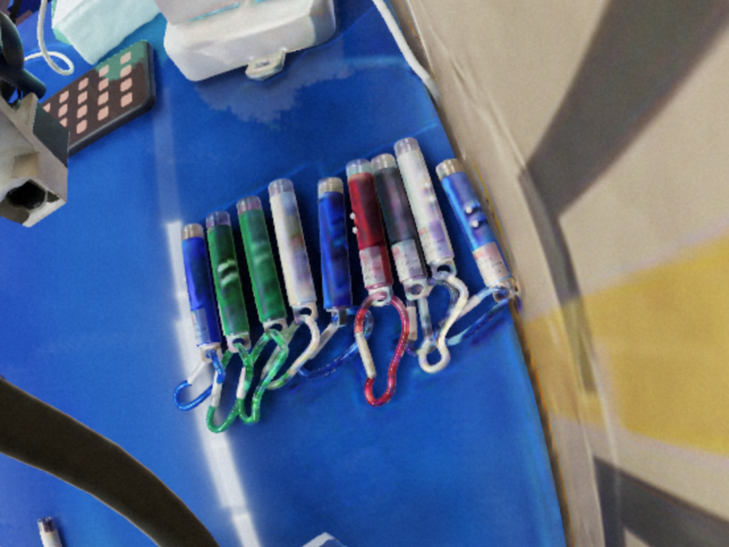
Find the distance between the black rectangular slab near [93, 105] and the camera. Round it. About 23 cm
The surface at [341, 140] is how far from the camera? Round it. About 21 cm
Camera distance of the surface at [275, 115]? Round it. About 22 cm
